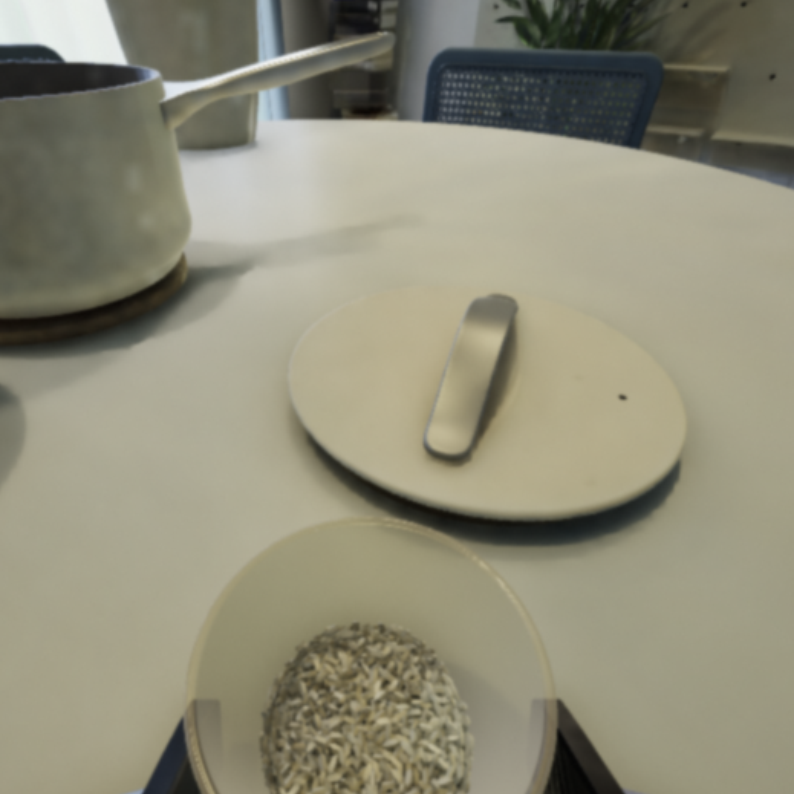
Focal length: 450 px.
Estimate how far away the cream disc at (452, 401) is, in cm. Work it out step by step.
Physical size ~ 18.9 cm
Opposite edges: (287, 378), (686, 435)
Size in pixels = sqrt((686 - 287)**2 + (435 - 378)**2) = 403 px
Depth = focal length * physical size / size in pixels = 450 * 18.9 / 403 = 21.1 cm
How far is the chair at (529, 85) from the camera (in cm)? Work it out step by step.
Physical size ~ 45.9 cm
Opposite edges: (427, 72), (654, 102)
Size in pixels = sqrt((654 - 427)**2 + (102 - 72)**2) = 229 px
Depth = focal length * physical size / size in pixels = 450 * 45.9 / 229 = 90.2 cm
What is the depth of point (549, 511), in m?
0.174
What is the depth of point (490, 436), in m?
0.202
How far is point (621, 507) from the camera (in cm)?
19.7
